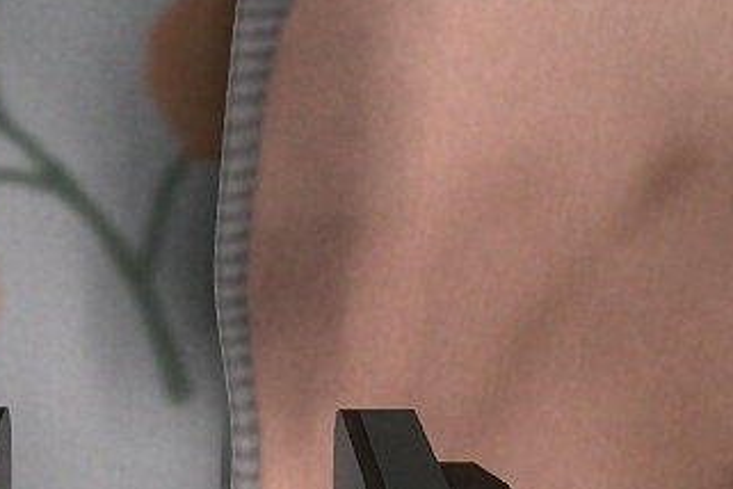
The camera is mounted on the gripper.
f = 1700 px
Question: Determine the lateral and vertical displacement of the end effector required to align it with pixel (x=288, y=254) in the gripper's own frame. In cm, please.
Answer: 1.2 cm to the right; 1.9 cm up

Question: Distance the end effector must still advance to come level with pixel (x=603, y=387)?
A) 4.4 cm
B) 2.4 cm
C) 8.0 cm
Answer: B

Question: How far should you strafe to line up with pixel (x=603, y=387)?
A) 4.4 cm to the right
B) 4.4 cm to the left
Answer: A

